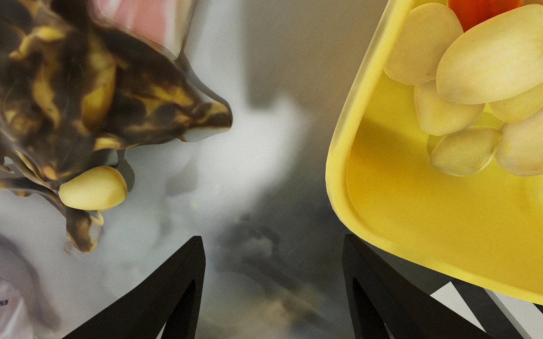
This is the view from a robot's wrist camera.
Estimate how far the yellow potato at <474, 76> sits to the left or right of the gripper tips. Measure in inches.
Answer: For the fingers to line up with the yellow potato at <474, 76>, the hand should shift 3.6 in right.
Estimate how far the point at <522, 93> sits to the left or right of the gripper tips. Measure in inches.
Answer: For the fingers to line up with the point at <522, 93>, the hand should shift 5.3 in right.
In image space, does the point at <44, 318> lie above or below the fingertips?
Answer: The point at <44, 318> appears below the fingertips in the picture.
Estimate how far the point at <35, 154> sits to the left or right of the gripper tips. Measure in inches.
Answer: For the fingers to line up with the point at <35, 154>, the hand should shift 5.6 in left.
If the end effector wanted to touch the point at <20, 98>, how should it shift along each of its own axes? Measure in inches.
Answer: The fingertips will meet the point at <20, 98> after a gripper-frame move of 5.2 in left, 1.4 in up and 2.9 in forward.
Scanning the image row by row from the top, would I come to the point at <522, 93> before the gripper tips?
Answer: Yes.
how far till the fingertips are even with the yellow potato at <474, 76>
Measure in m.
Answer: Along the tool axis, the yellow potato at <474, 76> sits beyond the tool tip by 0.057 m.
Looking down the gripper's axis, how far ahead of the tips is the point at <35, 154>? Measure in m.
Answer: The axial distance from the jaws to the point at <35, 154> is 0.077 m.
